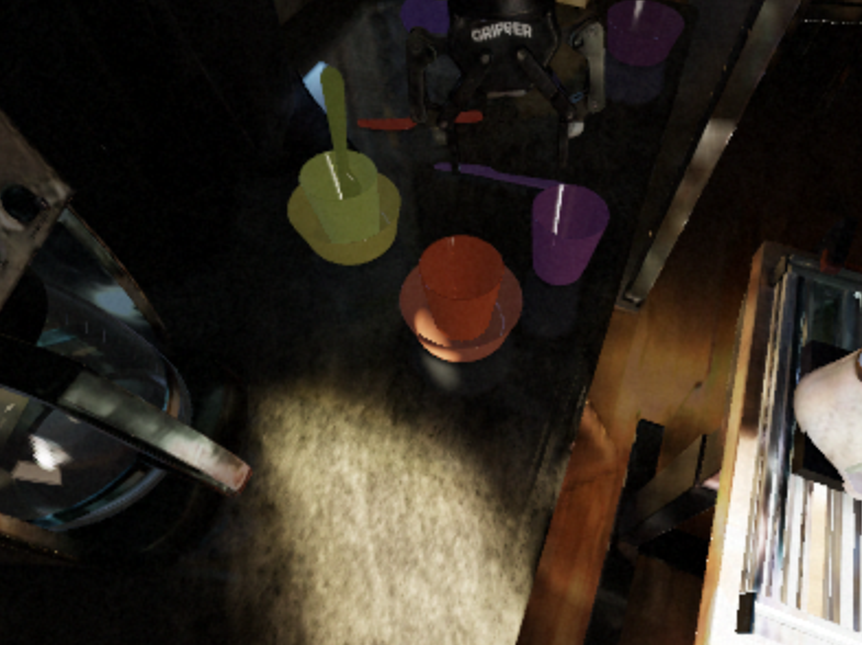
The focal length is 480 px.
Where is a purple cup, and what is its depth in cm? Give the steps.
Location: (558, 216)
Edge pixels: (571, 184), (571, 283)
Apparent span = 283 - 184 = 99 px
Physical span: about 10.1 cm
Distance from the camera = focal length * physical span / apparent span = 480 * 10.1 / 99 = 49.0 cm
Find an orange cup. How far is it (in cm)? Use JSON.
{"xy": [459, 303], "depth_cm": 41.4}
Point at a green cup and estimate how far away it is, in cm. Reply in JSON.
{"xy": [352, 213], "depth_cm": 48.1}
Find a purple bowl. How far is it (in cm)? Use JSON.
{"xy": [656, 25], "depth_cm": 77.4}
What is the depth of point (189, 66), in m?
0.507
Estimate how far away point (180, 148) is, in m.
0.533
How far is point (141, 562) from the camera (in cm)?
37.2
